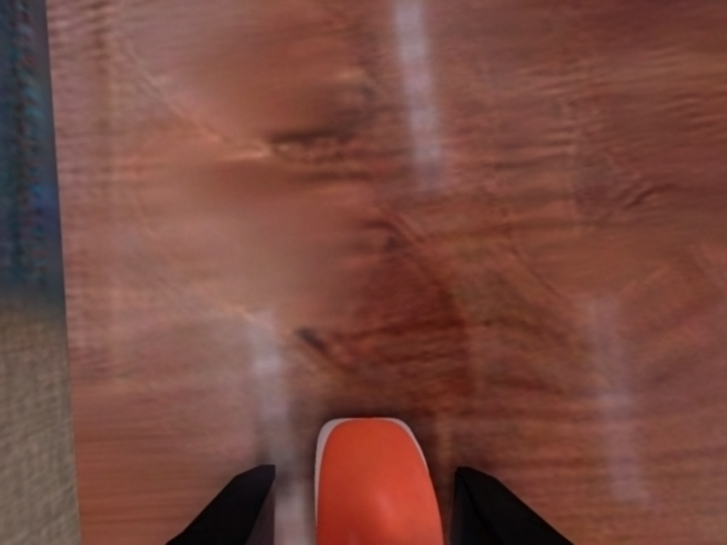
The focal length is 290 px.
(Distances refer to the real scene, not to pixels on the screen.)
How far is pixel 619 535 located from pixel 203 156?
189mm

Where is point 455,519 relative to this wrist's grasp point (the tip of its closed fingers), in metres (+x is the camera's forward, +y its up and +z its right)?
(0.000, -0.002, 0.028)

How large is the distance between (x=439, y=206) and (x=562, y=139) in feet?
0.155

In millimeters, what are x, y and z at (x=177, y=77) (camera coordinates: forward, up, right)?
(96, 67, -64)

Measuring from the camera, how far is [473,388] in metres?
0.102

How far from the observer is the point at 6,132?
11.5 centimetres

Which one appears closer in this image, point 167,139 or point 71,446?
point 167,139

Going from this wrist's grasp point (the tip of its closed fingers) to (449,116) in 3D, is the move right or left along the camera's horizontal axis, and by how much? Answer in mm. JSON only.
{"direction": "right", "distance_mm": 30}

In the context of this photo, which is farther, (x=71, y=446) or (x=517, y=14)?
(x=71, y=446)

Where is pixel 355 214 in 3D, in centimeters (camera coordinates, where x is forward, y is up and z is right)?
(10.0, 2.0, -0.3)

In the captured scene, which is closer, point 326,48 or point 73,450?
point 326,48

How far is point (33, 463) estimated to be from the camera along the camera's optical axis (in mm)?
116

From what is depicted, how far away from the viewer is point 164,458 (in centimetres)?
9.5

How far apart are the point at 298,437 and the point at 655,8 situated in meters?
0.189

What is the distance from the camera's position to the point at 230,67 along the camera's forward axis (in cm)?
9.8

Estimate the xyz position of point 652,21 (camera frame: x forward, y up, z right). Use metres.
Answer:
(0.107, 0.085, 0.097)

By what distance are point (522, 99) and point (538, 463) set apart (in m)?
0.123

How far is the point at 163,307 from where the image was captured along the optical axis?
0.095 meters

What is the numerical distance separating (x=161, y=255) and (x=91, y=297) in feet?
0.091

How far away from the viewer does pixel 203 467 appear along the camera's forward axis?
0.096 metres

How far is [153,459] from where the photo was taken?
0.095 meters

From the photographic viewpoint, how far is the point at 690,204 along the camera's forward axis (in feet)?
0.353

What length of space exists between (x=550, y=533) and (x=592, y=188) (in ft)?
0.328

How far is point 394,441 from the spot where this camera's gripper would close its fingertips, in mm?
27
